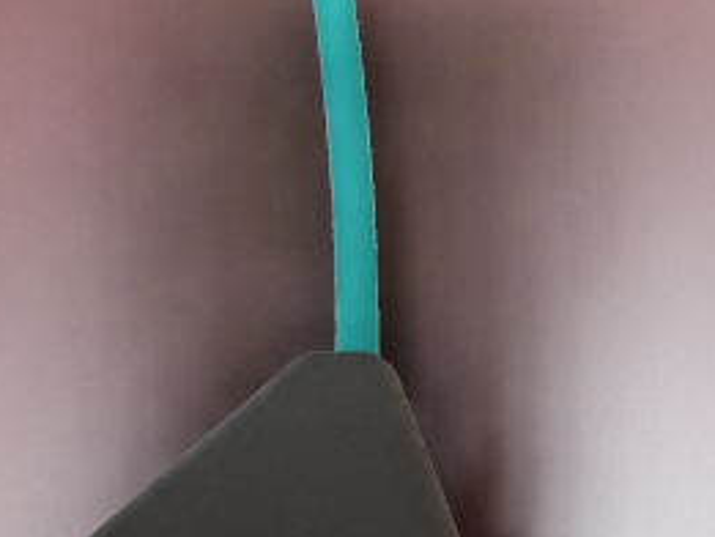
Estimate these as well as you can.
The actual distance between the teal wire near (365, 267) and the point at (160, 308) is close to 1.2 centimetres.
From the lens, the point at (97, 439) is about 9.6 centimetres away.
From the viewpoint of this photo, the teal wire near (365, 267) is 9.3 centimetres away.
The camera sees the point at (160, 308) at a depth of 9.7 centimetres.
The distance between the camera and the point at (379, 302) comes out to 9.5 centimetres.
The distance from the camera to the point at (86, 417) is 9.6 centimetres.
The depth at the point at (110, 253) is 9.7 centimetres.
